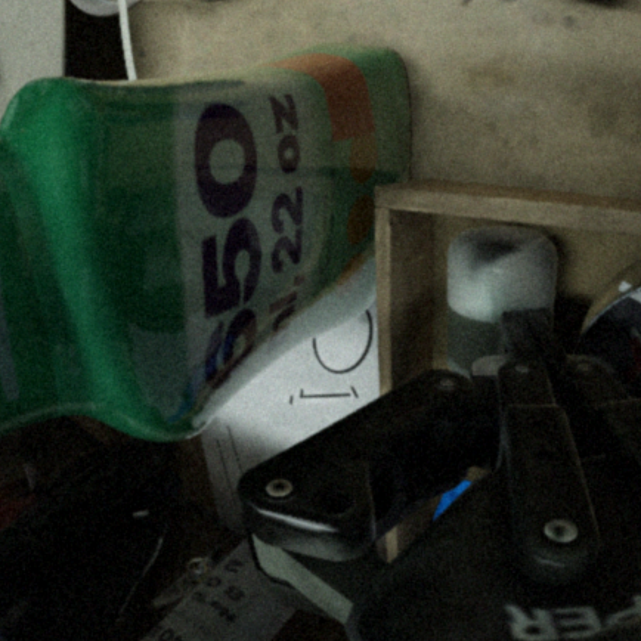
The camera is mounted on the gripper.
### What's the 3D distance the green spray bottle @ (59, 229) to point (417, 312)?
Roughly 5 inches in a straight line.

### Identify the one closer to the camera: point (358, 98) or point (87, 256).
Point (87, 256), it seems.

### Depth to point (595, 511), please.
It's 3 inches away.

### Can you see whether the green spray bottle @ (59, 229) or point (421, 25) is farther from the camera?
Point (421, 25) is more distant.

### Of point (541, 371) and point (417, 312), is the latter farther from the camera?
Yep.

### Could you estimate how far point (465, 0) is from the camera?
That's 6 inches.

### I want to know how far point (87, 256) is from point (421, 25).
Roughly 6 inches.

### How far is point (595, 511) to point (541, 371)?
Roughly 2 inches in a straight line.

